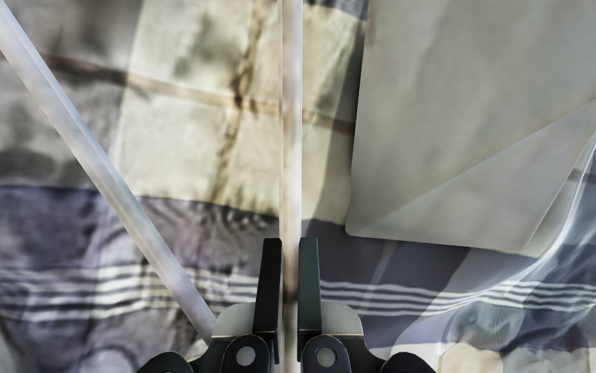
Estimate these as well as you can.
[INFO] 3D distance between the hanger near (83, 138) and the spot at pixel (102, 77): 13.5 cm
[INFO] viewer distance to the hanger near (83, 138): 8.8 cm
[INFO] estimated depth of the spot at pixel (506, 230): 24.5 cm
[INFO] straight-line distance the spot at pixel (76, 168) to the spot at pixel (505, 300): 47.4 cm
